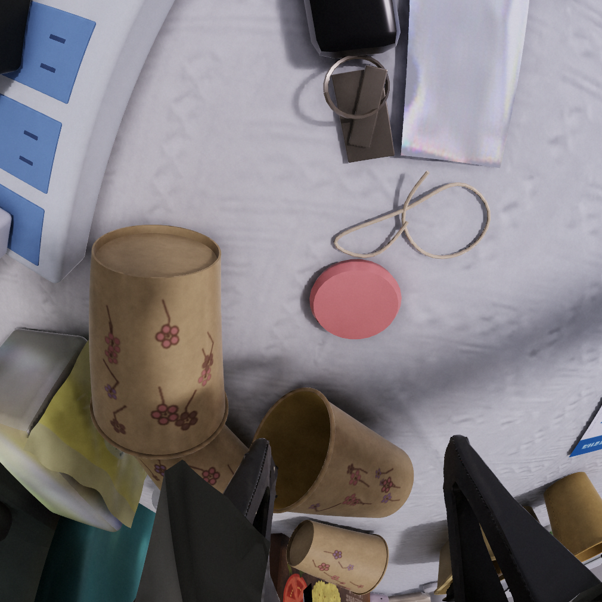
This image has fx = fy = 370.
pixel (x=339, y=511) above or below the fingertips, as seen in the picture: Below
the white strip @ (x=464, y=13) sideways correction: Right: 1.5 inches
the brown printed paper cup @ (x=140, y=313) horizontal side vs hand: Left
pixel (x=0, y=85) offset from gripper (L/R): Left: 5.3 inches
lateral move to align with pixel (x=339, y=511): Left: 0.2 inches
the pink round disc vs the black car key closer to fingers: The pink round disc
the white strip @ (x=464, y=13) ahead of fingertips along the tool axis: 3.0 inches
